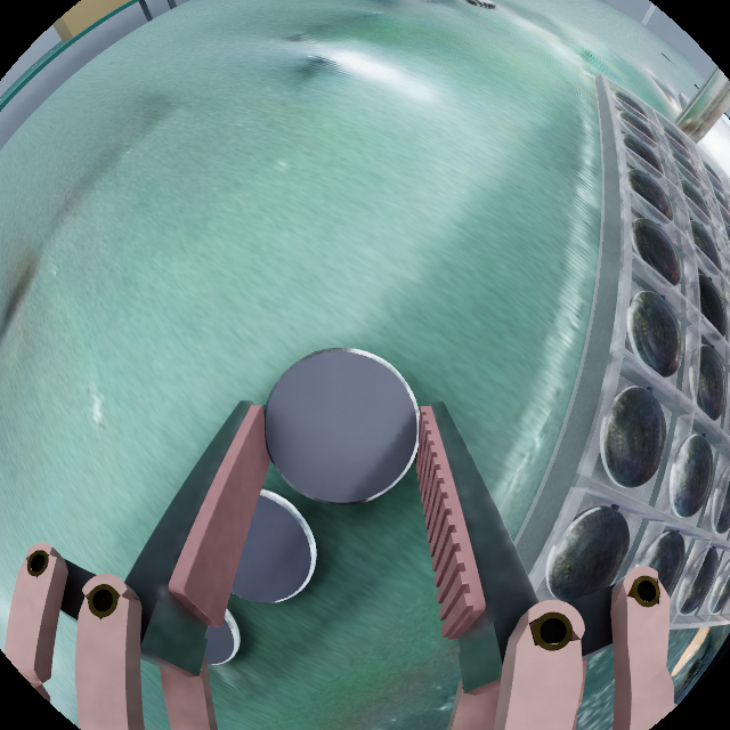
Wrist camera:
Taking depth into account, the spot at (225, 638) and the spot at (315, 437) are 96 mm apart.
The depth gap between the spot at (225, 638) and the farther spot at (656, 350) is 21 mm.
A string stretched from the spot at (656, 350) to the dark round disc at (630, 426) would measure 42 mm.
